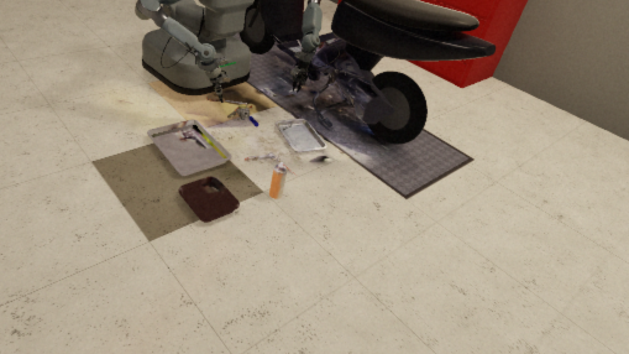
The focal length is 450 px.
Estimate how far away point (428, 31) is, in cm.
222.2
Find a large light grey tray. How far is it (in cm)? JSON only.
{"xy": [179, 141], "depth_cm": 241.5}
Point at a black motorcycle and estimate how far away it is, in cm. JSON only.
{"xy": [419, 26], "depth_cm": 219.1}
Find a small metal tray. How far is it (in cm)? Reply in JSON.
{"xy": [303, 134], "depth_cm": 264.0}
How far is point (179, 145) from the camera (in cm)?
238.8
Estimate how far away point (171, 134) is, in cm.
246.0
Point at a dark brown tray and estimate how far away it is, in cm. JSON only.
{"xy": [204, 197], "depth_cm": 206.4}
